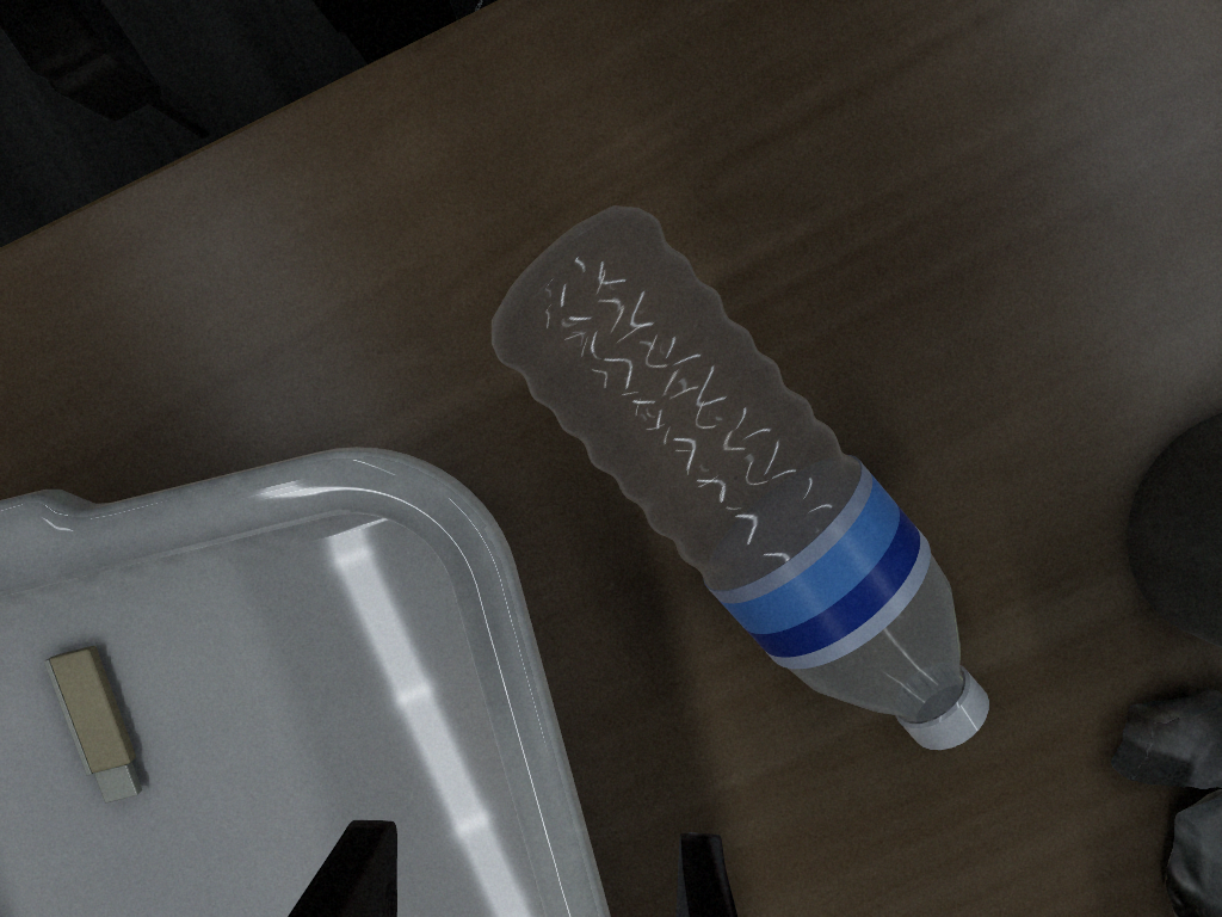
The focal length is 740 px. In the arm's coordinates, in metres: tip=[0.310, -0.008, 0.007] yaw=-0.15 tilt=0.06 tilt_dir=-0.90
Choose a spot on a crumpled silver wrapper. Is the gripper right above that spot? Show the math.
Crumpled silver wrapper: at (1150, 742)
Where the gripper would land: (552, 730)
Error right in the picture ≈ 0.214 m
Error up in the picture ≈ -0.054 m
Picture right, in the arm's axes = (cos(yaw), sin(yaw)) = (cos(-0.15), sin(-0.15)) = (0.989, -0.149)
Picture up, in the arm's axes = (-sin(yaw), cos(yaw)) = (0.149, 0.989)
Move = error right · picture right + error up · picture up = 0.214 · (0.989, -0.149) + (-0.054) · (0.149, 0.989) = (0.204, -0.085) m
Target = tip + move = (0.310, -0.008) + (0.204, -0.085) = (0.514, -0.093) m
Length of the move = √(0.204² + (-0.085)²) = 0.221 m
Lined up (within 0.02 m)? 0.221 ≥ 0.02, so no
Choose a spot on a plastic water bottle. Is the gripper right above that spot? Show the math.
Plastic water bottle: at (660, 357)
Where the gripper would land: (552, 730)
Error right in the picture ≈ 0.028 m
Error up in the picture ≈ 0.086 m
Picture right, in the arm's axes = (cos(yaw), sin(yaw)) = (cos(-0.15), sin(-0.15)) = (0.989, -0.149)
Picture up, in the arm's axes = (-sin(yaw), cos(yaw)) = (0.149, 0.989)
Move = error right · picture right + error up · picture up = 0.028 · (0.989, -0.149) + 0.086 · (0.149, 0.989) = (0.041, 0.081) m
Target = tip + move = (0.310, -0.008) + (0.041, 0.081) = (0.351, 0.073) m
Length of the move = √(0.041² + 0.081²) = 0.091 m
Lined up (within 0.02 m)? 0.091 ≥ 0.02, so no
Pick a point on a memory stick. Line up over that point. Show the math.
Memory stick: at (104, 743)
Where the gripper would land: (552, 730)
Error right in the picture ≈ -0.160 m
Error up in the picture ≈ -0.046 m
Picture right, in the arm's axes = (cos(yaw), sin(yaw)) = (cos(-0.15), sin(-0.15)) = (0.989, -0.149)
Picture up, in the arm's axes = (-sin(yaw), cos(yaw)) = (0.149, 0.989)
Move = error right · picture right + error up · picture up = -0.160 · (0.989, -0.149) + (-0.046) · (0.149, 0.989) = (-0.165, -0.022) m
Target = tip + move = (0.310, -0.008) + (-0.165, -0.022) = (0.145, -0.030) m
Length of the move = √((-0.165)² + (-0.022)²) = 0.166 m
Lined up before moving (within 0.02 m)? 0.166 ≥ 0.02, so no
